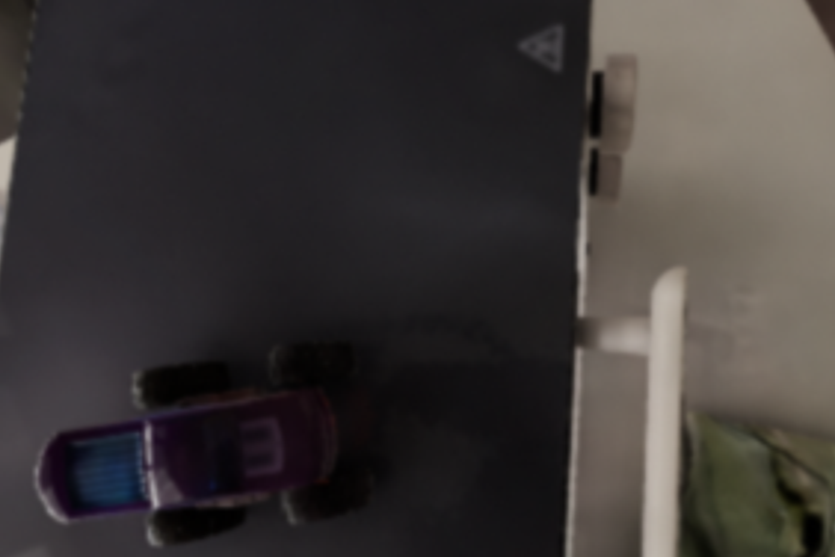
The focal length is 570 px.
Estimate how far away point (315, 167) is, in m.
0.199
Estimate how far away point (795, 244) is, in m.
0.401
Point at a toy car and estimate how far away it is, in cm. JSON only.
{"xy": [223, 439], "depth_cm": 14.5}
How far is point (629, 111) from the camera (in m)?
0.230
